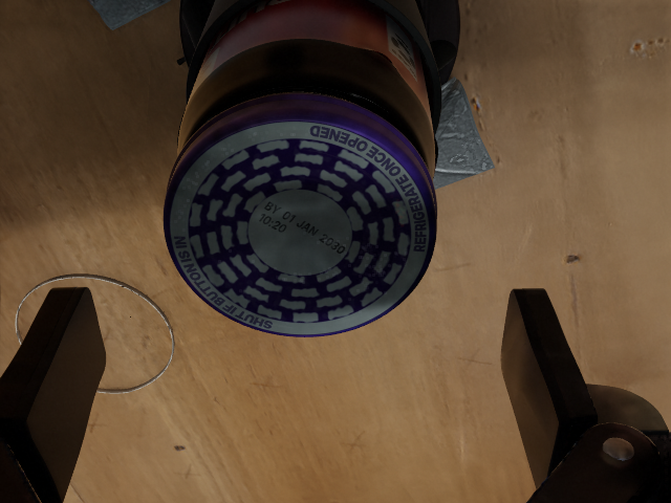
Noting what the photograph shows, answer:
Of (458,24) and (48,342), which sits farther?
(458,24)

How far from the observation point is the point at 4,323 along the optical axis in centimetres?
38.2

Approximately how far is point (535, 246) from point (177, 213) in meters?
0.214

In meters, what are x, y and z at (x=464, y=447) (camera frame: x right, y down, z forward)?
(0.073, 0.112, 0.432)

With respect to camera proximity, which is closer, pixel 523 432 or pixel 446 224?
pixel 523 432

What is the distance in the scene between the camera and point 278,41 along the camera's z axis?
0.622 feet

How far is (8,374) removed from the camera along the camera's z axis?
0.130 m

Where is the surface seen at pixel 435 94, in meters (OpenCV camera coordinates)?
(0.031, -0.048, 0.233)

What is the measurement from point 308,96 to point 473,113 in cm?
15.6

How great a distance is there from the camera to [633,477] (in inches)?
4.30

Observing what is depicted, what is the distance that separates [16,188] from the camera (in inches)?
13.16

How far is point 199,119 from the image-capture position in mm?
186

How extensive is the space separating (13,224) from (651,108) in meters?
0.281

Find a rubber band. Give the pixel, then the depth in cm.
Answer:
(49, 280), 36.2 cm

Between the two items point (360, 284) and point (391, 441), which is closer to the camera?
point (360, 284)

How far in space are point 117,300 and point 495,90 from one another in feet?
0.667

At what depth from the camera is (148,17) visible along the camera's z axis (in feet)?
0.946

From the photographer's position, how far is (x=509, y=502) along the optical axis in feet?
1.511
